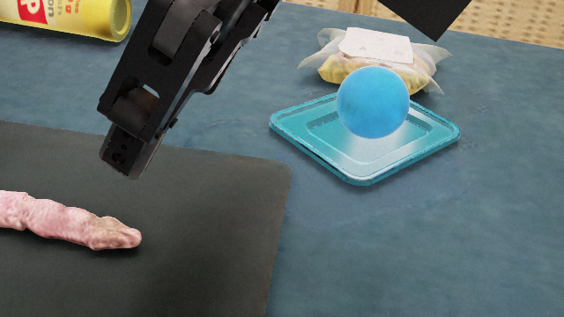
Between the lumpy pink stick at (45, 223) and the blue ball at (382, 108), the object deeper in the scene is the blue ball.
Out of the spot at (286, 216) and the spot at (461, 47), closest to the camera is the spot at (286, 216).
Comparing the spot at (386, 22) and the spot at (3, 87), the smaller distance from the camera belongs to the spot at (3, 87).
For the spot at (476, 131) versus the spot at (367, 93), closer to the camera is the spot at (367, 93).
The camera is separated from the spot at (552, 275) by 37.4 cm.
